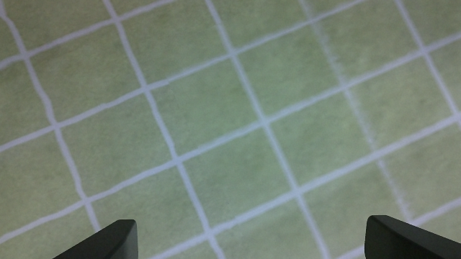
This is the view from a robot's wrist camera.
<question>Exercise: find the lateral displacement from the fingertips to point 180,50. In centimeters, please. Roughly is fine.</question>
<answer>2 centimeters to the left, roughly.</answer>
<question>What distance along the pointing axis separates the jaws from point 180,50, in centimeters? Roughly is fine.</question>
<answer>14 centimeters in the pointing direction.</answer>
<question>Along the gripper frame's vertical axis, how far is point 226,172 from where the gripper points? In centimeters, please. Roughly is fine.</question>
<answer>Go 3 centimeters down.</answer>
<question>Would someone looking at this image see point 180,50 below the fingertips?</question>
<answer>No.</answer>
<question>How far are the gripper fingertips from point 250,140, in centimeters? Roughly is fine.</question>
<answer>Around 12 centimeters to point 250,140.</answer>
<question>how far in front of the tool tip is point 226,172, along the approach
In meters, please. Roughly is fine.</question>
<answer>0.12 meters or so.</answer>
